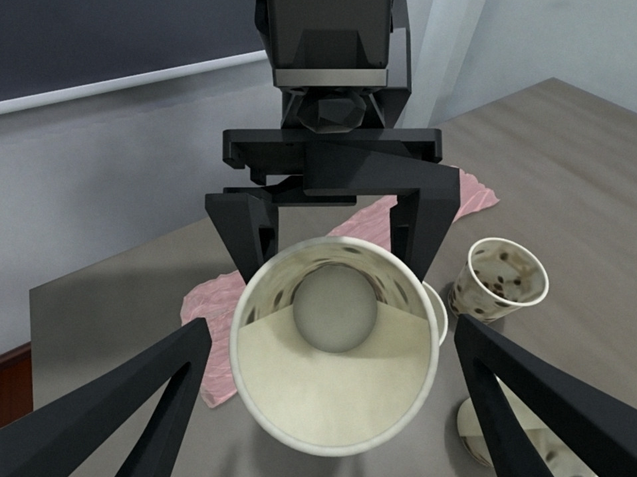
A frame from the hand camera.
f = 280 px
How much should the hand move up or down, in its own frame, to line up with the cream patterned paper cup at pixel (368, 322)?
0.059 meters down
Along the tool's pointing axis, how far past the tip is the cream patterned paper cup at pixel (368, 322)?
0.060 meters
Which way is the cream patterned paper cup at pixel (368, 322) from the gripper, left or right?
right
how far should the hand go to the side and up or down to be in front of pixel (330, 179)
0.001 meters to the left / 0.045 meters up
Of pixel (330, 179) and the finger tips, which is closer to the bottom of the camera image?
the finger tips
